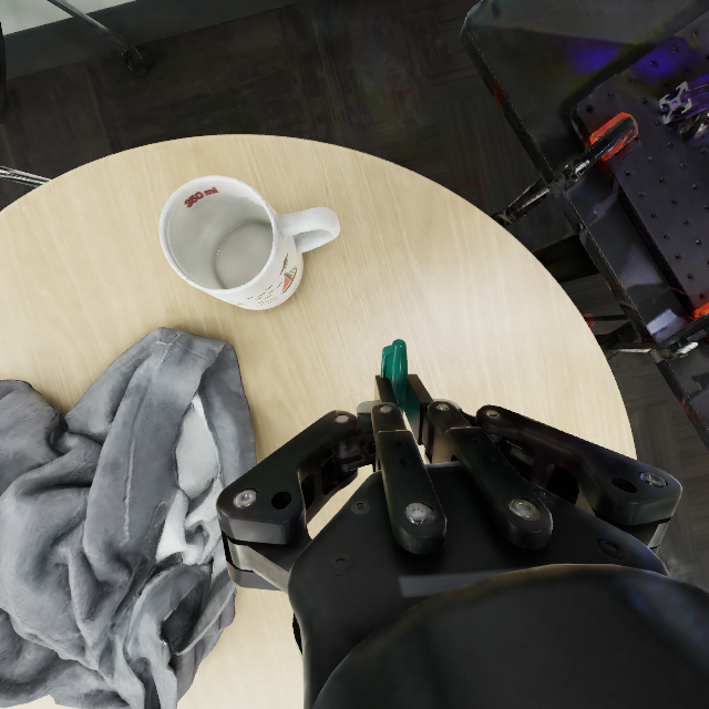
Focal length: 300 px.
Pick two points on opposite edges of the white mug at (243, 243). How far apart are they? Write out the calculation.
Physical size ≈ 8.6 cm
Opposite edges: (225, 301), (259, 194)
Apparent size = √((259 − 225)² + (301 − 194)²) = 112 px
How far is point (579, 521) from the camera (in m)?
0.077
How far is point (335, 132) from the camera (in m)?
1.045
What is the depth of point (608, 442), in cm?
35.8
